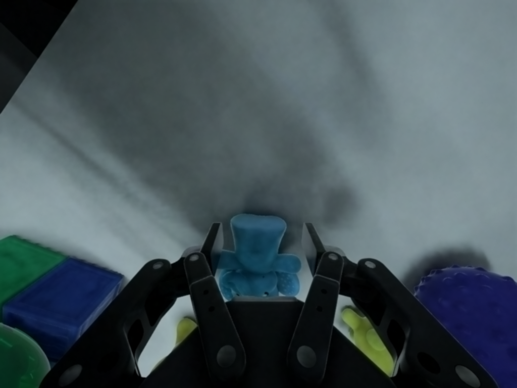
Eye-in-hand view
- Is the surface at (82, 126) less than 100 millimeters from where the fingers end?
- no
- How far ahead, along the approach direction, is the surface at (408, 254) from the gripper fingers?
- 9 millimeters
- Please report the left/right offset of the surface at (408, 254) from the gripper.
- 141 millimeters to the right
